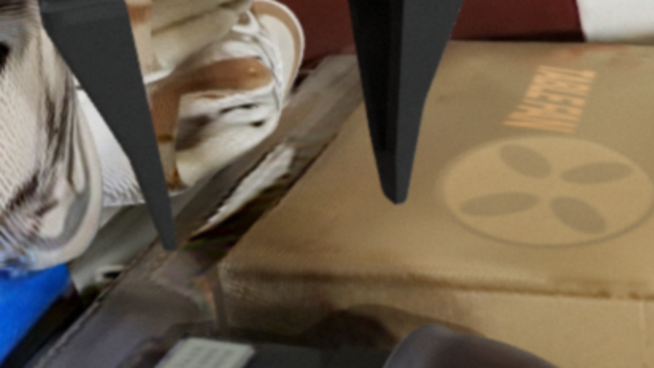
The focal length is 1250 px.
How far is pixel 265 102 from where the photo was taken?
67.4 centimetres

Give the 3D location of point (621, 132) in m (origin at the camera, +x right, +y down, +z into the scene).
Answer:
(0.140, -0.024, 0.597)

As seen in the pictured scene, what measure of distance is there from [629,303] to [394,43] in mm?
199

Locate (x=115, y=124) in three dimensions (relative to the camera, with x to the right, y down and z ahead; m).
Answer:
(-0.053, -0.015, 0.315)

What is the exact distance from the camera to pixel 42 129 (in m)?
0.522

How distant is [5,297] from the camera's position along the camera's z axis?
0.599 m

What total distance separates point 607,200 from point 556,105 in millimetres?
109

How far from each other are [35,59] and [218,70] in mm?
184

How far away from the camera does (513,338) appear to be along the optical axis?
1.682 ft

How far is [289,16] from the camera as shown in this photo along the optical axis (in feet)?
2.587

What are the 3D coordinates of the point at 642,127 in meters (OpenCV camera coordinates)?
(0.150, -0.027, 0.600)

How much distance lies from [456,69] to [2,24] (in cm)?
29.5

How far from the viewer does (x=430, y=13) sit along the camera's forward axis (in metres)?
0.322

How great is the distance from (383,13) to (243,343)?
228mm

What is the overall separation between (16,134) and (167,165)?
10.7 centimetres

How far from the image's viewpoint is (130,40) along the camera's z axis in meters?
0.303

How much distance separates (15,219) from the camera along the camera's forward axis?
544mm

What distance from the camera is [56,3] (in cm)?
31.1
